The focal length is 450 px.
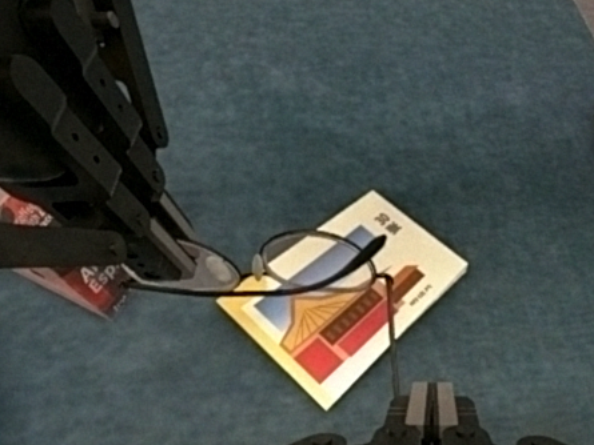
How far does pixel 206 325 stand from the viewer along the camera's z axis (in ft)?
1.079

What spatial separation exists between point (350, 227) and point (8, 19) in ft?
0.738

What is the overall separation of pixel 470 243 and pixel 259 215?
16.6 centimetres

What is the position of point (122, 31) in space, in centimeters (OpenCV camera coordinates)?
(-5.5, -6.3, 20.6)

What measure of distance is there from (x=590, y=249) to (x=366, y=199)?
18.3 centimetres

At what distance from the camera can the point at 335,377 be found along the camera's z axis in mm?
281

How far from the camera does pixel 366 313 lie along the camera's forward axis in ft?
0.995

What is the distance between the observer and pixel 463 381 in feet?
0.884

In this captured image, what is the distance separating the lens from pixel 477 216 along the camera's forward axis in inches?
13.75

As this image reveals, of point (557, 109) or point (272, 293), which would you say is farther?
point (557, 109)

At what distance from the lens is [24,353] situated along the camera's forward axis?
0.338m

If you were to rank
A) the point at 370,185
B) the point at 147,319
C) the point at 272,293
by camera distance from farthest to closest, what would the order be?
1. the point at 370,185
2. the point at 147,319
3. the point at 272,293

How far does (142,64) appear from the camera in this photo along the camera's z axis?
0.214 m

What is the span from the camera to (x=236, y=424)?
282 millimetres

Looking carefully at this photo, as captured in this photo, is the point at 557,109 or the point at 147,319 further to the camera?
the point at 557,109

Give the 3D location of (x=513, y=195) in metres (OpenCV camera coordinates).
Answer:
(0.183, -0.024, 0.357)

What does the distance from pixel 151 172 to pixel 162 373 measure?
16.0 cm
